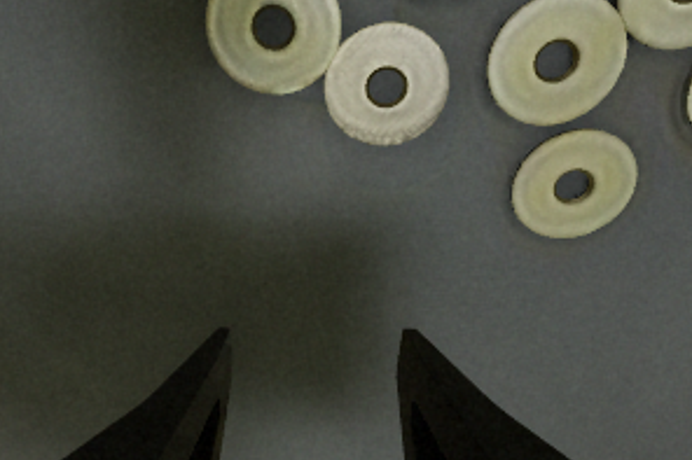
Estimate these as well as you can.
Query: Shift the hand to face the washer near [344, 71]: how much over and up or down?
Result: 0.007 m to the right / 0.058 m up
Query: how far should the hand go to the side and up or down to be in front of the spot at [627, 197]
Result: 0.084 m to the right / 0.024 m up
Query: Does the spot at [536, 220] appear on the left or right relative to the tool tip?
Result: Right
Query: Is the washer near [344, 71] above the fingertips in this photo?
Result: Yes
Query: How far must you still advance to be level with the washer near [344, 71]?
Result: Roughly 0.033 m
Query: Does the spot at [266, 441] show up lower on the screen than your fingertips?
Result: Yes
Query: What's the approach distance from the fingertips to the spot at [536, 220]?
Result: Roughly 0.033 m
